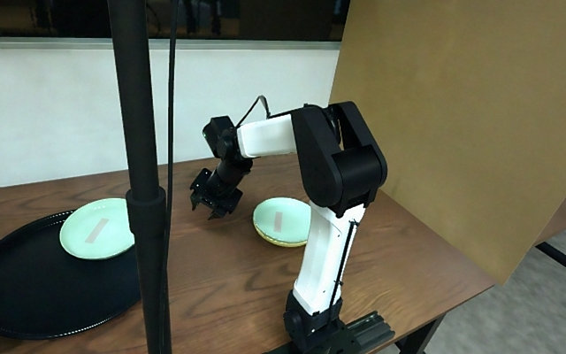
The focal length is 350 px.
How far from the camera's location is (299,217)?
3.271 feet

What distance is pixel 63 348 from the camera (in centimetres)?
61.7

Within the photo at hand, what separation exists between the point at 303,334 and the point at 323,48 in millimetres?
978

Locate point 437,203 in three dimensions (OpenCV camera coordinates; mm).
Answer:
(454, 79, 1028)

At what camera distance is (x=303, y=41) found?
3.991 feet

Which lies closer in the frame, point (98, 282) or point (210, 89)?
point (98, 282)

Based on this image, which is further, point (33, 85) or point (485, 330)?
point (485, 330)

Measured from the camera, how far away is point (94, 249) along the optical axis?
0.801 meters

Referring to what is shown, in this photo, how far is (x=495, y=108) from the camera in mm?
840

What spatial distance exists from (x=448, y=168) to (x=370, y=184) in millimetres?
650

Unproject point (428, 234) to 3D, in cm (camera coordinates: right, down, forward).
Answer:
(43.3, 17.0, 103.8)

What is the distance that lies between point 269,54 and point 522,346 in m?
1.735

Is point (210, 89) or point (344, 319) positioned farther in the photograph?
point (210, 89)

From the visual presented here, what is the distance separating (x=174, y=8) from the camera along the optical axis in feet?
0.684

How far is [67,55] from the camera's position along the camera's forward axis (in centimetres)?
86.7

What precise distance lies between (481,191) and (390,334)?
45.5 cm

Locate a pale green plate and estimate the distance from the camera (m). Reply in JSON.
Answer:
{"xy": [104, 223], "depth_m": 0.858}

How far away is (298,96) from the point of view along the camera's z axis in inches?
50.60
